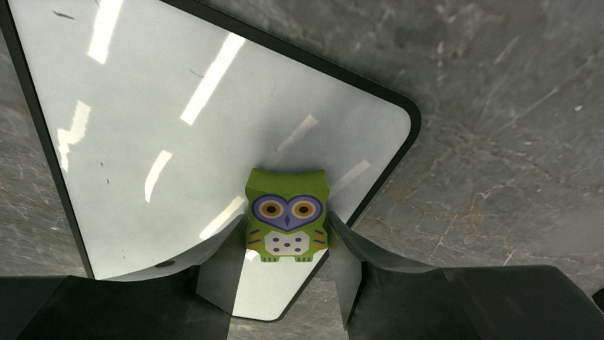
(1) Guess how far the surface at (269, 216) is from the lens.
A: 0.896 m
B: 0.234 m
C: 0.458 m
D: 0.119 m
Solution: D
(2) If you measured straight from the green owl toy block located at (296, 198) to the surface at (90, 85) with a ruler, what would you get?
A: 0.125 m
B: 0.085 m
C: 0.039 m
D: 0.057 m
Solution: A
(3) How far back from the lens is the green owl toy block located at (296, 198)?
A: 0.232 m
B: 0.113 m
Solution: B
